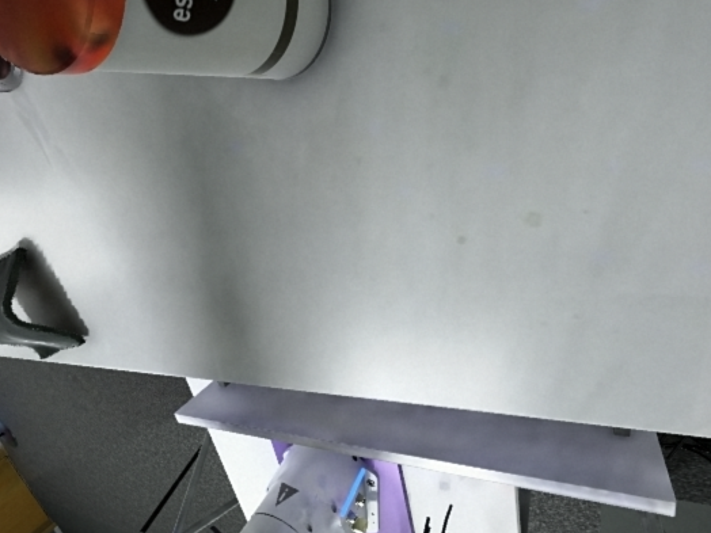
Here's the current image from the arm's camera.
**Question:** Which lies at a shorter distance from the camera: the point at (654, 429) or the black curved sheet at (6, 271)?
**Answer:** point at (654, 429)

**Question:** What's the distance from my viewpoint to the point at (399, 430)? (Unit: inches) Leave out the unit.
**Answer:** 17.3

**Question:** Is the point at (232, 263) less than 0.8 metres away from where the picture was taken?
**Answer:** yep

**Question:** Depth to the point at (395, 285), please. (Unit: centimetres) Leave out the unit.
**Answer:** 26.4

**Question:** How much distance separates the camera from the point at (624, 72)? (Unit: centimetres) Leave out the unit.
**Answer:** 17.1

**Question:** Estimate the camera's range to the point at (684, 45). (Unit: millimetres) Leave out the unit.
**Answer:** 159

